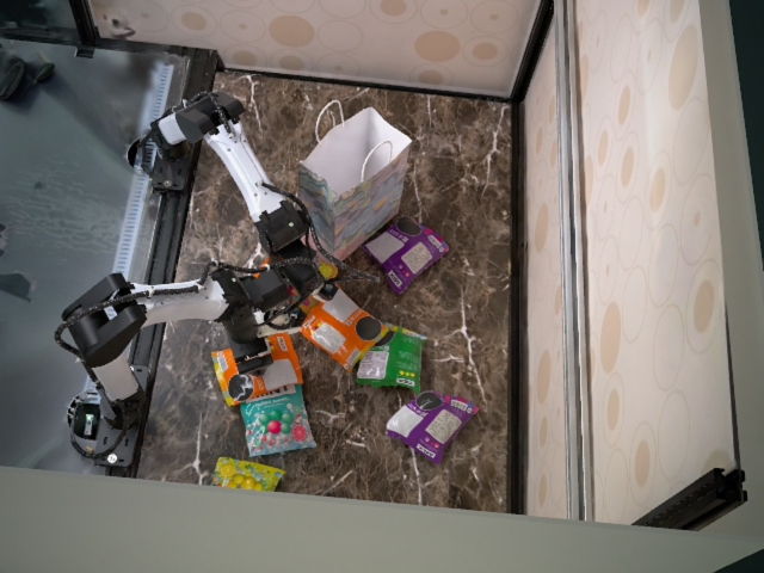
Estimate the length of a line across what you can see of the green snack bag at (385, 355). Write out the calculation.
Actual size ≈ 11.4 cm
Endpoints: (364, 352), (420, 362)
Apparent size = √((420 - 364)² + (362 - 352)²) = 57 px
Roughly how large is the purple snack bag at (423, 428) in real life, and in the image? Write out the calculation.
Actual size ≈ 12.3 cm
Endpoints: (410, 446), (447, 395)
Apparent size = √((447 - 410)² + (446 - 395)²) = 63 px
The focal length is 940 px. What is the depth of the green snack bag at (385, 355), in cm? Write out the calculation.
Depth = focal length × actual size / apparent size = 940 × 11.4 / 57 = 188.0 cm
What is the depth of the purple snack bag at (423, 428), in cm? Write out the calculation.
Depth = focal length × actual size / apparent size = 940 × 12.3 / 63 = 183.5 cm
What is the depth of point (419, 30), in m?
2.142
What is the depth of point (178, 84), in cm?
218.6
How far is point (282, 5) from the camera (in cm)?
209.9
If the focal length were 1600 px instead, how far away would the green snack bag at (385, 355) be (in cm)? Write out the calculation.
Depth = focal length × actual size / apparent size = 1600 × 11.4 / 57 = 320.0 cm
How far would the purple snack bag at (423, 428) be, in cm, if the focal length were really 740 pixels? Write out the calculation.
Depth = focal length × actual size / apparent size = 740 × 12.3 / 63 = 144.5 cm
